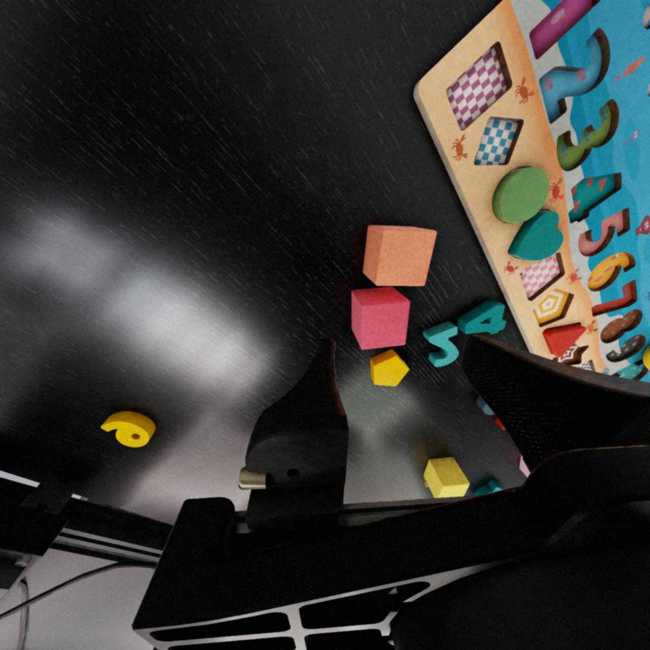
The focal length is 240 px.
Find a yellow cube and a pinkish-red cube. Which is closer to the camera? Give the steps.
Yellow cube: pixel (439, 483), depth ≈ 28.4 cm
Pinkish-red cube: pixel (385, 316), depth ≈ 16.7 cm
Comparison: 16.7 < 28.4
Answer: pinkish-red cube
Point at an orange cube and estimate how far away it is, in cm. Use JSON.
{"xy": [406, 254], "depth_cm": 14.9}
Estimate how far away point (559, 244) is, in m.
0.181
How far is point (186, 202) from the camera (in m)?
0.153
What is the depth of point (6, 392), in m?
0.197
